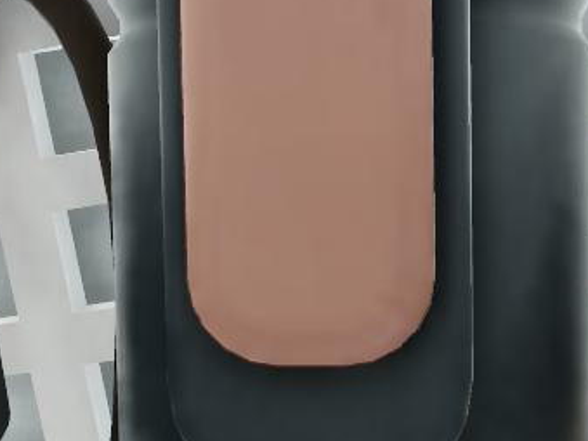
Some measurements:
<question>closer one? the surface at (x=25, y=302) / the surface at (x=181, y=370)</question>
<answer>the surface at (x=181, y=370)</answer>
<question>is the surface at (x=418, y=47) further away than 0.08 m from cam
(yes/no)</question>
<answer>no</answer>
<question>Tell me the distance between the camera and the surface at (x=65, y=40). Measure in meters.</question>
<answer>0.095 m</answer>
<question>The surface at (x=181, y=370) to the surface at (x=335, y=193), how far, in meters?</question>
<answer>0.011 m</answer>
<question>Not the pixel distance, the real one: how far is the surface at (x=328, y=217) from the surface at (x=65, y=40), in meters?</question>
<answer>0.052 m</answer>
